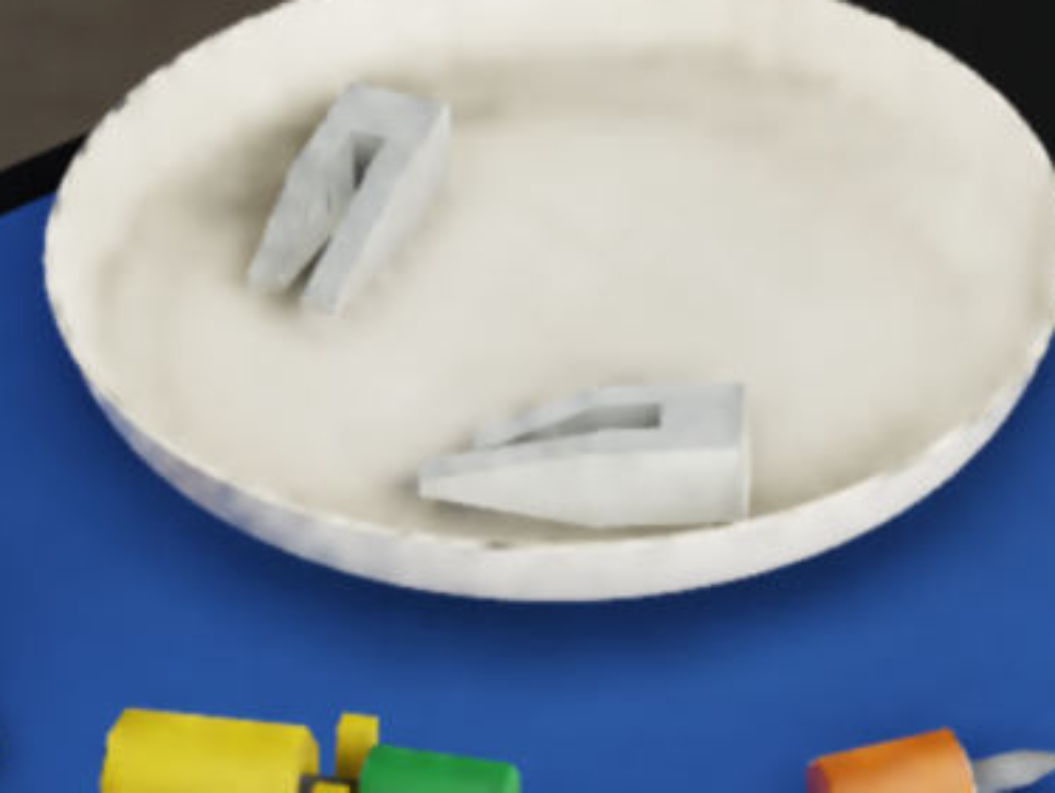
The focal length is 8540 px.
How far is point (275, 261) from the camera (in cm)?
165.9
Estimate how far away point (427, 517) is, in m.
1.60
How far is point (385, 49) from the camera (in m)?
1.72
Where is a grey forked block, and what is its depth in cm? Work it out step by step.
Pixel: (593, 464)
Endpoints: (428, 459), (749, 452)
Apparent size = sqrt((749 - 428)^2 + (459 - 452)^2) = 321 px
Real size: about 6.1 cm
Distance = focal length * real size / apparent size = 8540 * 6.1 / 321 = 162.3 cm
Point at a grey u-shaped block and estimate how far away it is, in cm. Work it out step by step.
Pixel: (376, 193)
Endpoints: (293, 160), (411, 234)
Apparent size = sqrt((411 - 293)^2 + (234 - 160)^2) = 139 px
Real size: about 2.8 cm
Distance = focal length * real size / apparent size = 8540 * 2.8 / 139 = 172.0 cm
